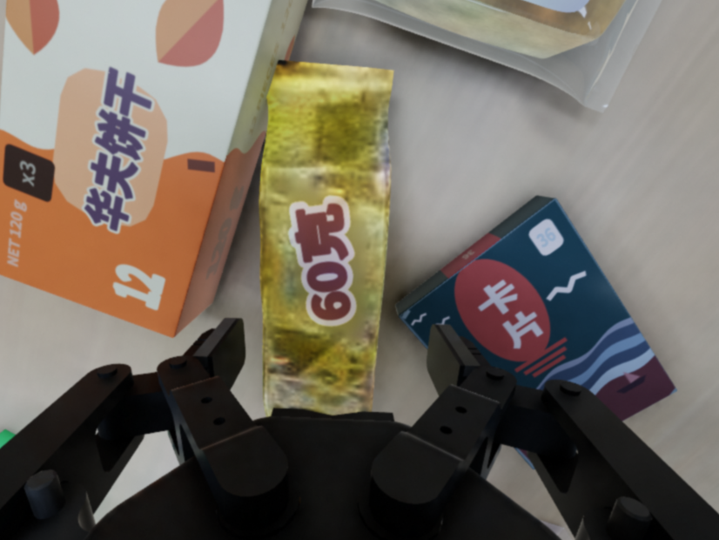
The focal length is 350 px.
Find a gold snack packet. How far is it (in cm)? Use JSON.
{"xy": [319, 341], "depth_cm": 17.2}
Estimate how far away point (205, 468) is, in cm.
6.4
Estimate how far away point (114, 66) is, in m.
0.127
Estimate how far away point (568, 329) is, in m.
0.194
